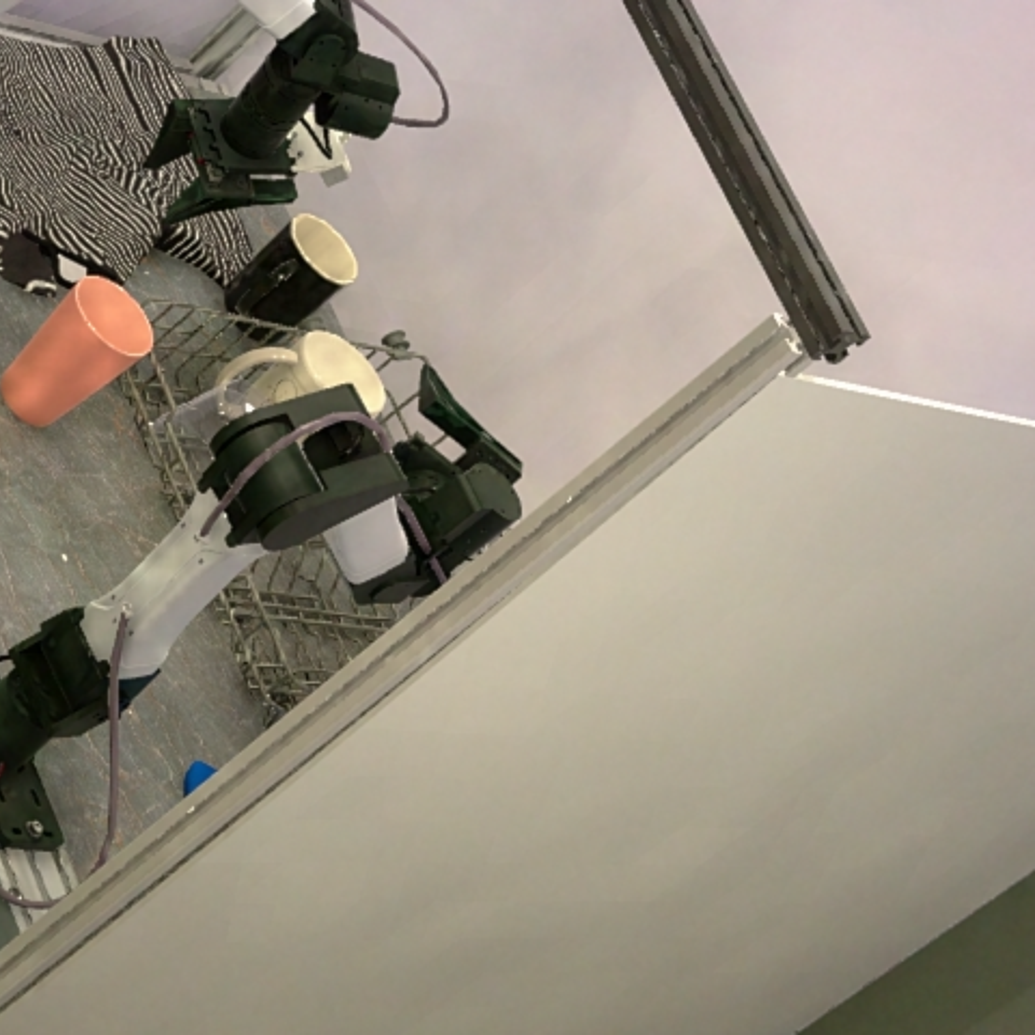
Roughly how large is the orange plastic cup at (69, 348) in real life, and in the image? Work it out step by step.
Actual span ≈ 14.7 cm
Edge pixels: (4, 398), (135, 300)
Span in the image = √((135 − 4)² + (398 − 300)²) = 164 px
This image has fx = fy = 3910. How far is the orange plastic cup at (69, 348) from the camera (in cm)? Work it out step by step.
Distance = focal length × actual span / span in the image = 3910 × 14.7 / 164 = 350.5 cm
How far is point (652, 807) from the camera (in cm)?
293.6
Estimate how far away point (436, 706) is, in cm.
259.8
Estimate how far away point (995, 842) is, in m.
3.349
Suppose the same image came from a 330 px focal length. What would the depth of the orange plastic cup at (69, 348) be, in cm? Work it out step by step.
Distance = focal length × actual span / span in the image = 330 × 14.7 / 164 = 29.6 cm
